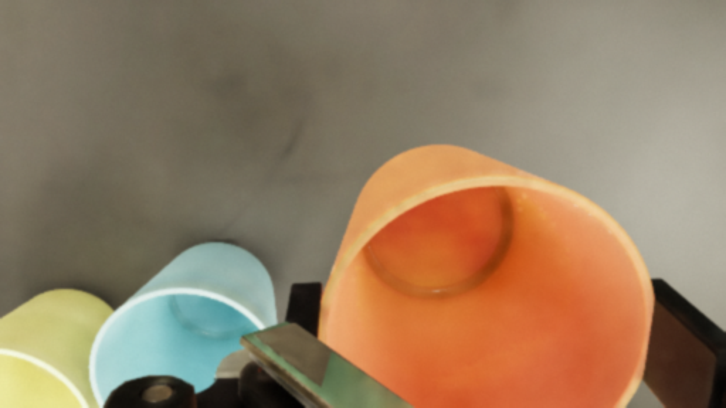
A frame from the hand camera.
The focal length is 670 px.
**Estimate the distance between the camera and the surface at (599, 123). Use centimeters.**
33.4 cm.

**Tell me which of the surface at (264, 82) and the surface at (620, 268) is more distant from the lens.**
The surface at (264, 82).

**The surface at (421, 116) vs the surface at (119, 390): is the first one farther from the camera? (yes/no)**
Yes.

